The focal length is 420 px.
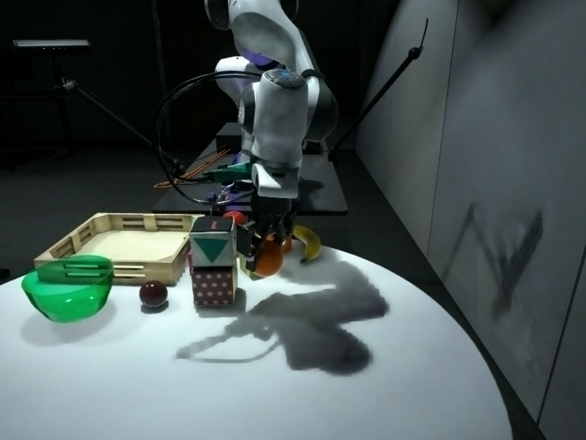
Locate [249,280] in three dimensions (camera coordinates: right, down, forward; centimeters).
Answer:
(-9.5, 13.4, 92.8)

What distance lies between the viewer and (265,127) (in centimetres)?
66.3

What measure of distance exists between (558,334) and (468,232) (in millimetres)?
728

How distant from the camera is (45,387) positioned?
642 millimetres

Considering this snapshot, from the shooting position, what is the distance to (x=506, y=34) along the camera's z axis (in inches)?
63.26

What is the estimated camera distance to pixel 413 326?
2.530 feet

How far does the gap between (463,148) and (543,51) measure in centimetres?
67.6

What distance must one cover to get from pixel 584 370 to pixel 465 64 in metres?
1.410

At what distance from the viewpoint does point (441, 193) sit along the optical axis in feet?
7.607

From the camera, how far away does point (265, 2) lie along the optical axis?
2.692 ft

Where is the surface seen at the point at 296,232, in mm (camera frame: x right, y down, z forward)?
(9, 34, 1113)

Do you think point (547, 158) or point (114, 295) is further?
point (547, 158)

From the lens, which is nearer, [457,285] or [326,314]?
[326,314]

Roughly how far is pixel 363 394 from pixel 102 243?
796mm

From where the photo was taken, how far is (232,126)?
2135 mm

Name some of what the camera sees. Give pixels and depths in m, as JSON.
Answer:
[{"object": "yellow banana", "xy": [312, 239], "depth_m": 1.032}, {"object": "orange fruit", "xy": [272, 261], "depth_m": 0.781}, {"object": "dark purple round fruit", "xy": [159, 295], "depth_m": 0.817}, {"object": "patterned block", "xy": [222, 284], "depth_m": 0.819}, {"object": "green bowl", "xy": [86, 293], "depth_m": 0.752}]

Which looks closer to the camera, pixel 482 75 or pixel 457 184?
pixel 482 75

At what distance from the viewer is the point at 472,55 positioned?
6.243 ft
